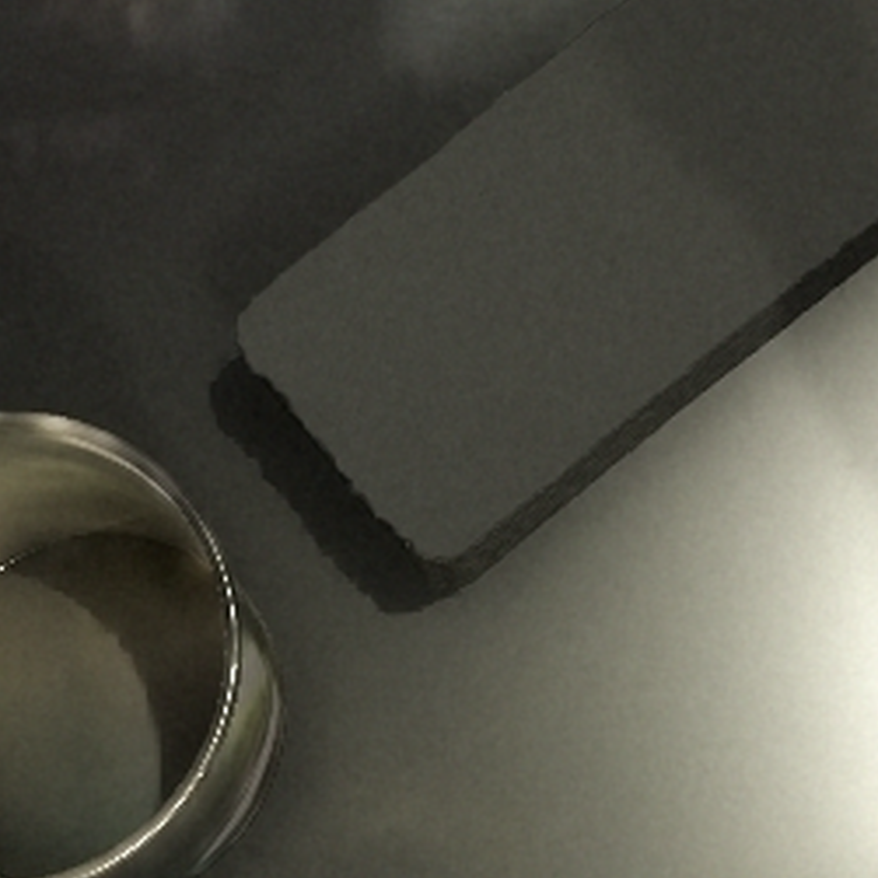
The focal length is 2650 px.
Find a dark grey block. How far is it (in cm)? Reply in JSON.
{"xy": [571, 180], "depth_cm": 39.8}
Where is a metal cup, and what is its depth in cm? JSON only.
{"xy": [57, 732], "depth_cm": 41.7}
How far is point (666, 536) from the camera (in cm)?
41.2
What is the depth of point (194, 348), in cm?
43.3
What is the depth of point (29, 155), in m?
0.445
